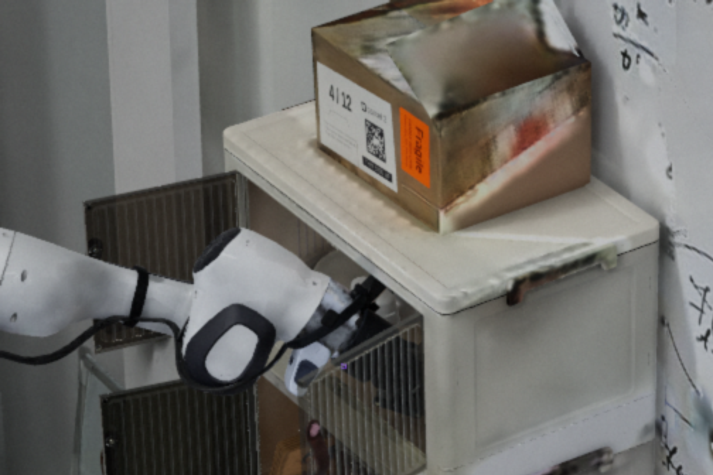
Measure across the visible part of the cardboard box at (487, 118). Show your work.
Actual size ≈ 32.5 cm
Edge pixels: (315, 118), (590, 118)
Size in pixels = 590 - 315 = 275 px
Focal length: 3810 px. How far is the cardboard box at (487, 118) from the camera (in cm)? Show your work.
Distance = focal length * actual size / size in pixels = 3810 * 32.5 / 275 = 450.3 cm
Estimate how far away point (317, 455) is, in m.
4.09
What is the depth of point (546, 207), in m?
4.30
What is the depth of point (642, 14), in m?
4.19
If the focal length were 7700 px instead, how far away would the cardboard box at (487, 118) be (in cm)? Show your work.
Distance = focal length * actual size / size in pixels = 7700 * 32.5 / 275 = 910.0 cm
